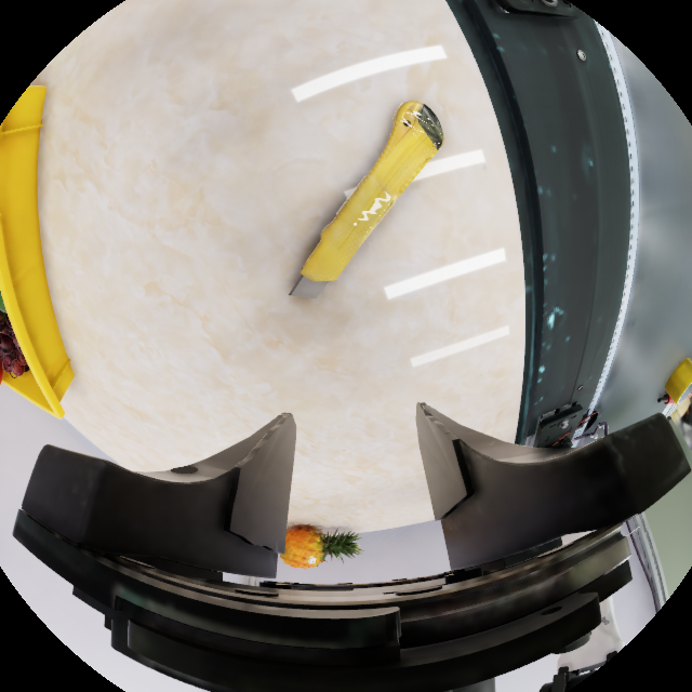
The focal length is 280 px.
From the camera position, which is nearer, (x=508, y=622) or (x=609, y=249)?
(x=508, y=622)

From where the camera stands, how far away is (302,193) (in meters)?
0.154

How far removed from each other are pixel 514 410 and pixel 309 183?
319mm

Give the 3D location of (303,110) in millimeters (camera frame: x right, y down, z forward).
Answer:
(-24, -135, 122)

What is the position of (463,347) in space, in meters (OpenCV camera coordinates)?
(0.102, 0.001, 0.231)

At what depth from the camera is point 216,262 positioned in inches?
7.10

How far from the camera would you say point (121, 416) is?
0.995 feet

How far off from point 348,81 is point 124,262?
20.7 cm

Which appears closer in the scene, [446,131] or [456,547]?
[456,547]

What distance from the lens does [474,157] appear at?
0.448 feet

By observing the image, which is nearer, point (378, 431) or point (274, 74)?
point (274, 74)

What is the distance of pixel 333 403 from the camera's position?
0.273 m

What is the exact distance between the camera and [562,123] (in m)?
0.108

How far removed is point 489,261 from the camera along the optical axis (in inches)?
7.14

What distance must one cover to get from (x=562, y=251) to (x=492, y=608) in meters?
0.241

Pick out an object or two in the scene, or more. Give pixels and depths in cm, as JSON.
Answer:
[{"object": "yellow utility knife", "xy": [412, 155], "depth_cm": 13.0}]

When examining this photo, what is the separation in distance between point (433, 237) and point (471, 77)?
0.115 m

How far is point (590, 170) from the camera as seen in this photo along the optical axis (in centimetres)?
12.5
